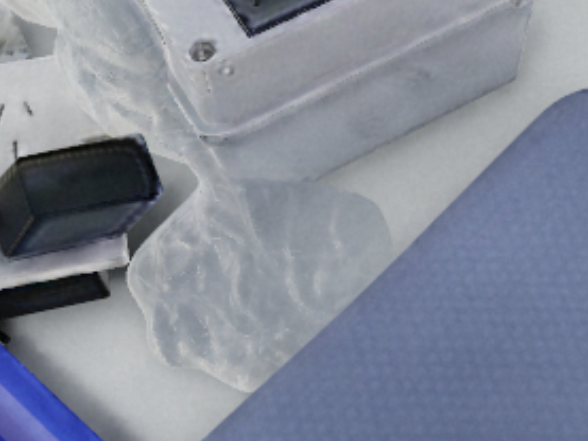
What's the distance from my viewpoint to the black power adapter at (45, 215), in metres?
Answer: 0.426 metres or so.
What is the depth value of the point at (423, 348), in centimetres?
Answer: Around 39.8 centimetres.
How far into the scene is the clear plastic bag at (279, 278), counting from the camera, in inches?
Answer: Estimated at 17.4 inches.
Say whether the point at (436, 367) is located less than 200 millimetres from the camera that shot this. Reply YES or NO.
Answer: NO
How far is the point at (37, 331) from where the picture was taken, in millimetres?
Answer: 473 millimetres, roughly.
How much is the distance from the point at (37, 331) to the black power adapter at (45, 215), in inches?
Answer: Around 2.7 inches, point to point.
